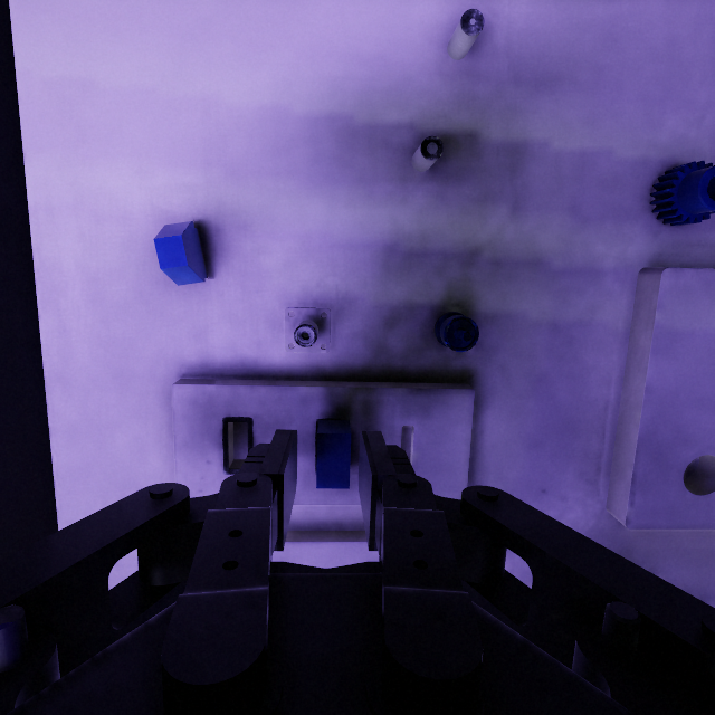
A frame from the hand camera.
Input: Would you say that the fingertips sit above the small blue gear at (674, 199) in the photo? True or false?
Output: False
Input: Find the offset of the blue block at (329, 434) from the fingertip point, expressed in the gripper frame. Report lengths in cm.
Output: 0.0cm right, 0.6cm up and 1.4cm forward
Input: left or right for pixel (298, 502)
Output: Left
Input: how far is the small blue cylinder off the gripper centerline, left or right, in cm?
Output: 4.5cm right
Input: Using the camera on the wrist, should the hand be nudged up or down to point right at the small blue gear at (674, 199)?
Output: Up
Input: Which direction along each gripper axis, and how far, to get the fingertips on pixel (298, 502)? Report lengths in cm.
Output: 1.2cm left, 2.9cm down and 3.0cm forward
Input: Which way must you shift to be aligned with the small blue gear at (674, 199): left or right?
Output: Right
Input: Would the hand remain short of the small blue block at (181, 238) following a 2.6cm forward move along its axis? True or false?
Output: False
